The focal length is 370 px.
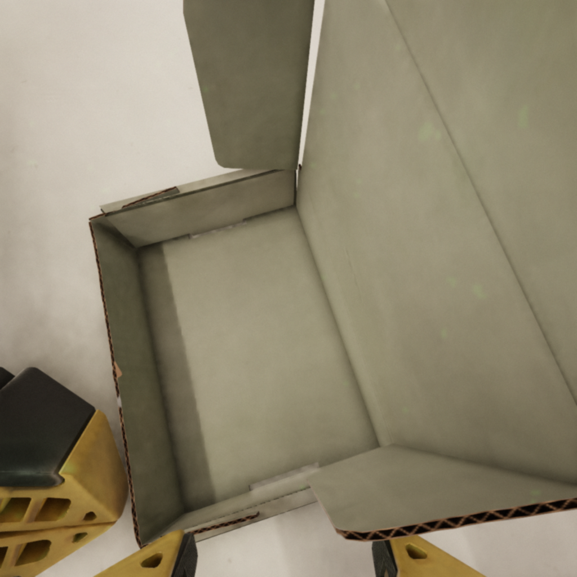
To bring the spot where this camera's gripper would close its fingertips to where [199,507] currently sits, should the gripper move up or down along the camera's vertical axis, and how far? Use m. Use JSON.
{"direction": "down", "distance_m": 0.033}

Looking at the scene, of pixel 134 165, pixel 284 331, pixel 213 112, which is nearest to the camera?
pixel 213 112

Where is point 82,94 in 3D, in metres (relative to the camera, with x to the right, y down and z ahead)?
(-0.141, -0.133, 0.251)

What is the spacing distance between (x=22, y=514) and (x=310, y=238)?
166mm

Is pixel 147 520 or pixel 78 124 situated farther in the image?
pixel 78 124

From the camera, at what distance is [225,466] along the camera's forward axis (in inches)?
6.98

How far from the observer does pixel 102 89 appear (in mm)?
252

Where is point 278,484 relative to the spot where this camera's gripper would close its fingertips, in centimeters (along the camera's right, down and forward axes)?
(-0.5, 1.7, 5.9)

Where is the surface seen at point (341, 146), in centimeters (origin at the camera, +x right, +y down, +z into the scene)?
(1.7, -4.7, 12.1)

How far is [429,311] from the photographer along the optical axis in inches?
3.51

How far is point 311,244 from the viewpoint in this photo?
0.206 metres

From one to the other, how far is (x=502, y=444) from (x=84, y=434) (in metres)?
0.138

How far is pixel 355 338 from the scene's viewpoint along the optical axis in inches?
6.29

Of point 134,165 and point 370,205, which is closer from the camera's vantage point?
point 370,205

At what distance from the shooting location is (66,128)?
0.242 metres

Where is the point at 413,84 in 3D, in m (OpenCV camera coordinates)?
(0.025, -0.041, 0.074)

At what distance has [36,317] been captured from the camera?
0.203 meters

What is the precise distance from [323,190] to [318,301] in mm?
69

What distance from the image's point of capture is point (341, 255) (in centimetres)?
15.0

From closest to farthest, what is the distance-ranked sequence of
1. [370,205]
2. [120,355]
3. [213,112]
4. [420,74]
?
[420,74] < [370,205] < [213,112] < [120,355]

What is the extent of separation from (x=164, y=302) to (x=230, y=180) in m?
0.076

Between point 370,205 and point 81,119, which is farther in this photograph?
point 81,119

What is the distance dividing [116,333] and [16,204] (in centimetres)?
13.0

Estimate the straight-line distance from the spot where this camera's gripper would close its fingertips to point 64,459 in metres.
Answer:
0.080

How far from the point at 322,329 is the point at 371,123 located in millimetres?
120

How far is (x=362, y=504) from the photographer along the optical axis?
7.3cm

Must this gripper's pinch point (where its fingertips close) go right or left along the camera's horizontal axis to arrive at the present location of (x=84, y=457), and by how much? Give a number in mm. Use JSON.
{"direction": "left", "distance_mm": 73}
